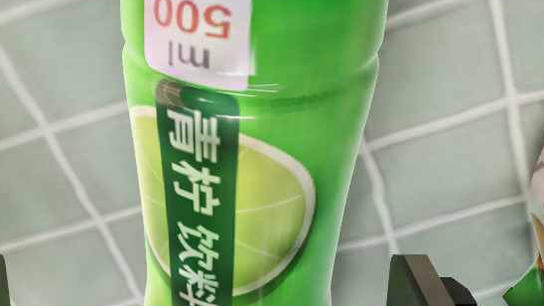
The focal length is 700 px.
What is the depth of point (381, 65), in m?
0.215
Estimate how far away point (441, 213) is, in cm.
24.5
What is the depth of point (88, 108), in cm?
22.5
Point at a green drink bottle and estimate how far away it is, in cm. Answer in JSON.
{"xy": [211, 26], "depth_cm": 14.4}
